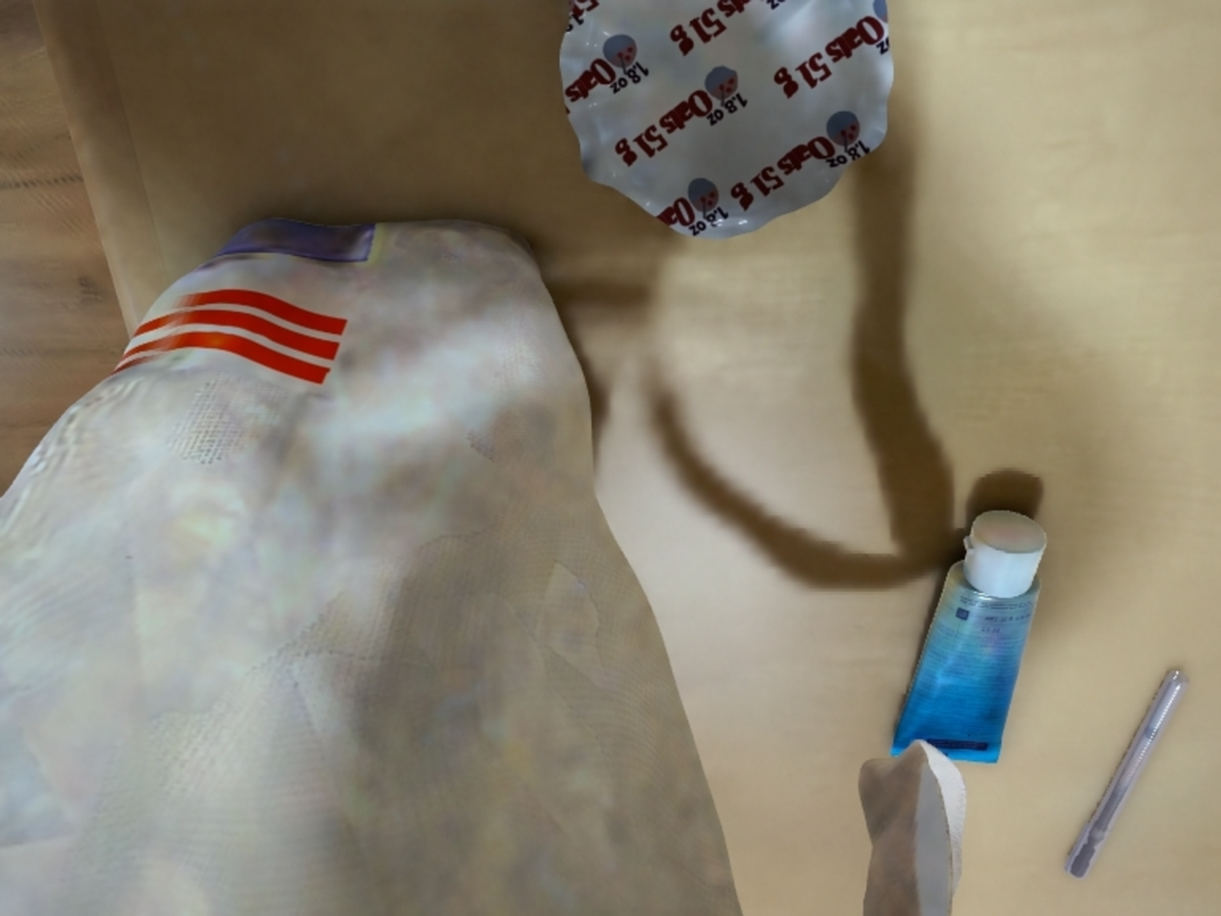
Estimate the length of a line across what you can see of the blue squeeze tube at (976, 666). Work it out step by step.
Real size ≈ 4.5 cm
Endpoints: (922, 653), (1017, 677)
Size in the image = √((1017 - 922)² + (677 - 653)²) = 98 px
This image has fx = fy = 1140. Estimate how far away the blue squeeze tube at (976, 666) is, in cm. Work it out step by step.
Depth = focal length · real size / size in the image = 1140 · 4.5 / 98 = 52.3 cm
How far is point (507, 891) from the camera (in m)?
0.26
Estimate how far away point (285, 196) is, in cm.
45.4
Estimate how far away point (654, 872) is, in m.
0.28
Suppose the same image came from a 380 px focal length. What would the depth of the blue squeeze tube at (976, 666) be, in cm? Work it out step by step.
Depth = focal length · real size / size in the image = 380 · 4.5 / 98 = 17.4 cm
